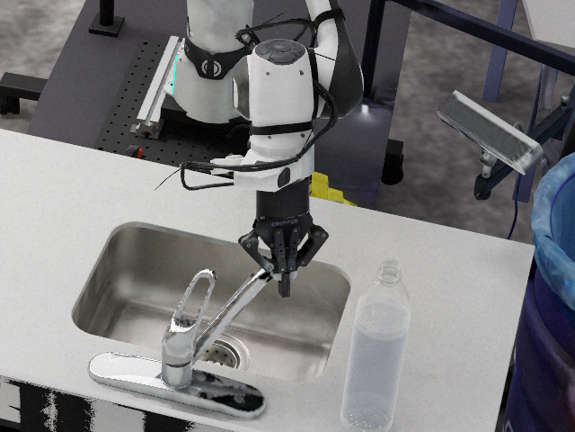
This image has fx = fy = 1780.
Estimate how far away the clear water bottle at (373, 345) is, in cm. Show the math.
Physical size ≈ 7.1 cm
Opposite edges: (351, 342), (405, 350)
Size in the image = √((405 - 351)² + (350 - 342)²) = 55 px
Depth = focal length · physical size / size in the image = 1780 · 7.1 / 55 = 229.8 cm
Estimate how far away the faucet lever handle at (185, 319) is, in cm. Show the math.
Physical size ≈ 14.0 cm
Opposite edges: (172, 365), (201, 269)
Size in the image = √((201 - 172)² + (365 - 269)²) = 100 px
Depth = focal length · physical size / size in the image = 1780 · 14.0 / 100 = 249.2 cm
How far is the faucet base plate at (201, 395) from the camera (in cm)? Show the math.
Physical size ≈ 25.6 cm
Opposite edges: (88, 362), (264, 404)
Size in the image = √((264 - 88)² + (404 - 362)²) = 181 px
Depth = focal length · physical size / size in the image = 1780 · 25.6 / 181 = 251.8 cm
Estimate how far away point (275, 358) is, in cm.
277.3
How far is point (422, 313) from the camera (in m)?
2.653
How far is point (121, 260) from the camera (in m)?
2.831
